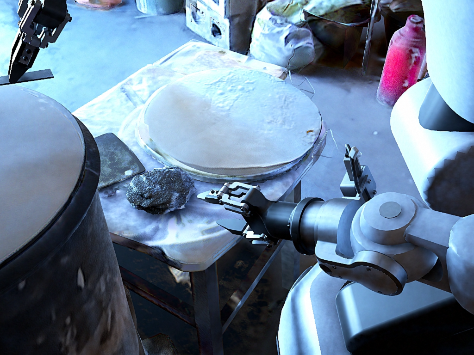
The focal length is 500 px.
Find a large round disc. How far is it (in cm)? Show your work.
Pixel: (286, 122)
Edge pixels: (144, 121), (322, 121)
Size in the image = 322 - 144 = 178 px
True size: about 38.0 cm
Depth = focal length * true size / size in the image = 500 * 38.0 / 178 = 106.7 cm
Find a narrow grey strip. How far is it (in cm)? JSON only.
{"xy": [48, 75], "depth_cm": 60.7}
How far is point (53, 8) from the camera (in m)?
0.52
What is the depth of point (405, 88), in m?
2.09
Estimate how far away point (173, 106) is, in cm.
109.5
